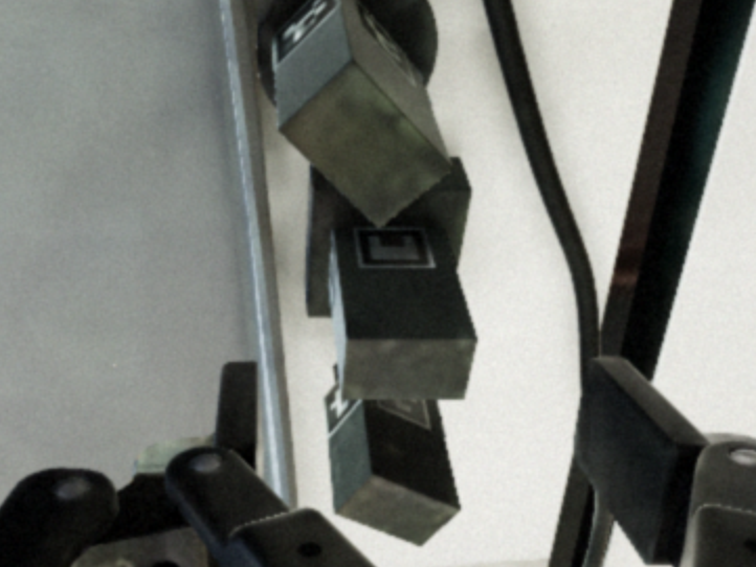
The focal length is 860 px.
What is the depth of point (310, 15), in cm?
18.5
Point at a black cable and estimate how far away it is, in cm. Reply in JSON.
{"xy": [589, 312], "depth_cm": 26.4}
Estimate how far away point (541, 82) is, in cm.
22.3
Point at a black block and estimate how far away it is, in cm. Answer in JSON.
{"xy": [340, 107], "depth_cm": 15.9}
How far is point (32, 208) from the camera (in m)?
0.245
